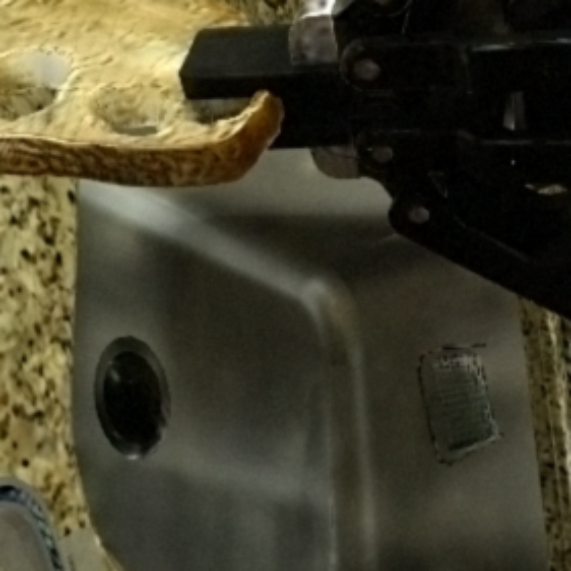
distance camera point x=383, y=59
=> 25.3 cm from the camera.
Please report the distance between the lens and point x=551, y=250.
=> Depth: 28.4 cm.
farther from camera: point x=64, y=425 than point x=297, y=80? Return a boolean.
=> true
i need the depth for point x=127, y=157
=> I'd say 26.3 cm.
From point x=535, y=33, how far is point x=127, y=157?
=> I'd say 9.0 cm.
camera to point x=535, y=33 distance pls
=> About 24.2 cm.
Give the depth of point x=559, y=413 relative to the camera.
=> Somewhere near 126.1 cm.
